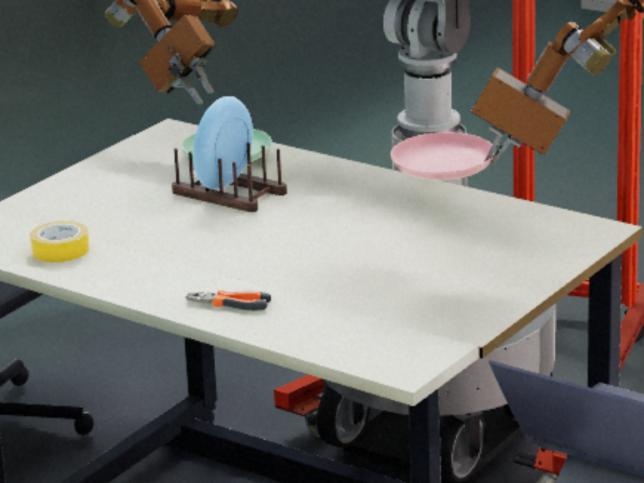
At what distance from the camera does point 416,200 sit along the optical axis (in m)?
4.290

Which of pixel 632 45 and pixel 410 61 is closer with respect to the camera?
pixel 410 61

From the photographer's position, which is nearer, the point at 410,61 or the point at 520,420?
the point at 520,420

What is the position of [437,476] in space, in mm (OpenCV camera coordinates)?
(202, 411, 3698)

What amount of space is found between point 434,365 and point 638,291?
1.787 m

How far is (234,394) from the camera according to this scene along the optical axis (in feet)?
16.911

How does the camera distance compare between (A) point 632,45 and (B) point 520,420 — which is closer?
(B) point 520,420

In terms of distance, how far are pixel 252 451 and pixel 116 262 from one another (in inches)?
34.11

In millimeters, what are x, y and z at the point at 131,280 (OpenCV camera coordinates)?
(-360, 74, 3992)

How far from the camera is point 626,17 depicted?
3744 mm

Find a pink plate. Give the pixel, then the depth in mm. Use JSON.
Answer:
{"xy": [437, 156], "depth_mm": 3950}

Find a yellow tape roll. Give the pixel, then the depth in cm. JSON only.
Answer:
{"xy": [61, 236], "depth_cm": 416.2}

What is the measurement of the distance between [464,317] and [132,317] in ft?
2.003

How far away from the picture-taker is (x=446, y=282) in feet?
12.891

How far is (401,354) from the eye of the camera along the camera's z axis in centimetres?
366.6

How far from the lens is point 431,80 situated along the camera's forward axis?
450.1cm

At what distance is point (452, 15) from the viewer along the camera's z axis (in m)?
4.432

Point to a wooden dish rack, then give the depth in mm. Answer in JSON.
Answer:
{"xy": [274, 185], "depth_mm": 4340}

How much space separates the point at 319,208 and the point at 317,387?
0.796m

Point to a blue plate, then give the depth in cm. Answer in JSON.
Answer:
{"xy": [233, 132], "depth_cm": 430.9}

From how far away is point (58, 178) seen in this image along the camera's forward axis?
14.691ft
